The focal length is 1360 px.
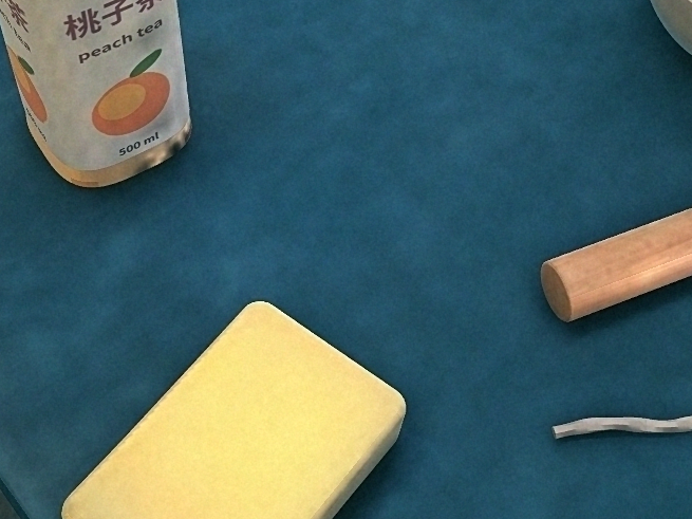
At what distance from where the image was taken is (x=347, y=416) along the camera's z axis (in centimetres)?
47.9

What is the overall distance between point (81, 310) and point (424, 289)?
13.6cm

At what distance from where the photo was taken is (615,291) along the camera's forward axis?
0.525 meters

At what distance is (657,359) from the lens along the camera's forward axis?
53.2cm

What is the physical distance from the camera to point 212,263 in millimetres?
550

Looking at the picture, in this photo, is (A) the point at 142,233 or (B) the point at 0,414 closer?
(B) the point at 0,414

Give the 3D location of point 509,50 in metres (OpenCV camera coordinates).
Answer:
(0.074, -0.094, 0.612)

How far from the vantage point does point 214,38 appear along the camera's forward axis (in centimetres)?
61.2

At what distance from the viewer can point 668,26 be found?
581mm

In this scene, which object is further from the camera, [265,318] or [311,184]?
[311,184]

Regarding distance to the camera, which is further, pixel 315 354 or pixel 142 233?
pixel 142 233

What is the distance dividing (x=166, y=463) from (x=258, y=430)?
0.033 m

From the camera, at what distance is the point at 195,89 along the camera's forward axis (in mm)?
596

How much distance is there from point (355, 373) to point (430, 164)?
4.95 inches

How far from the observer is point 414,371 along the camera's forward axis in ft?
1.728

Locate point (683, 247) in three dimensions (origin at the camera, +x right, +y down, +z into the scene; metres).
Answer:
(0.131, -0.005, 0.530)

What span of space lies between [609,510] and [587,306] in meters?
0.078
